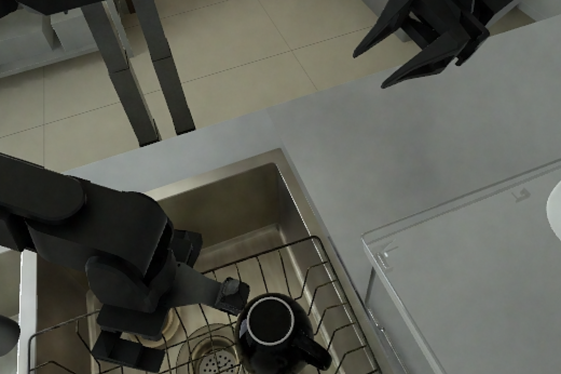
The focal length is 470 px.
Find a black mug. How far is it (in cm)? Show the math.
Location: (273, 339)
Opposite edges: (240, 363), (310, 322)
Size in pixels = sqrt((310 - 240)^2 + (363 - 322)^2) = 81 px
Physical size: about 10.2 cm
Depth = focal length * physical size / size in pixels = 470 * 10.2 / 81 = 59.2 cm
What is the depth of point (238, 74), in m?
2.22
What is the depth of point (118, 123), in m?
2.07
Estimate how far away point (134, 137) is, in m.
2.00
